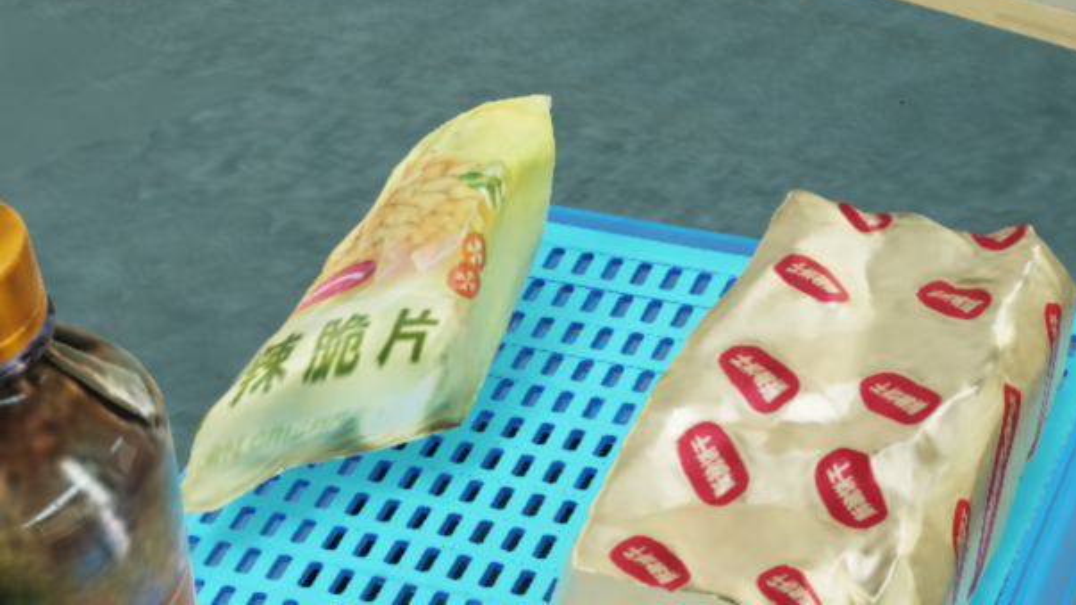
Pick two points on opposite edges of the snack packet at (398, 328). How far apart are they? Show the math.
Real span ≈ 4.3 cm
Endpoints: (323, 270), (478, 390)
Span in the image = √((478 − 323)² + (390 − 270)²) = 196 px
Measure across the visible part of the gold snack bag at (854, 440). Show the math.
Real span ≈ 7.7 cm
Endpoints: (669, 367), (1011, 503)
Span in the image = √((1011 − 669)² + (503 − 367)²) = 368 px
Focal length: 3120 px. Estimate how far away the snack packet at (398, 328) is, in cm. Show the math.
Depth = focal length × real span ÷ span in the image = 3120 × 4.3 ÷ 196 = 68.4 cm
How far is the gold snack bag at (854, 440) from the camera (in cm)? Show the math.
Depth = focal length × real span ÷ span in the image = 3120 × 7.7 ÷ 368 = 65.3 cm
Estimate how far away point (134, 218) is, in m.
0.950
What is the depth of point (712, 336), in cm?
66.3
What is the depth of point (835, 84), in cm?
97.5
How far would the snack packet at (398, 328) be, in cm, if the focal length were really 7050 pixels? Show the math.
Depth = focal length × real span ÷ span in the image = 7050 × 4.3 ÷ 196 = 154.7 cm
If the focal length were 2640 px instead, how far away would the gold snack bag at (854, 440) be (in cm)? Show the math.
Depth = focal length × real span ÷ span in the image = 2640 × 7.7 ÷ 368 = 55.2 cm
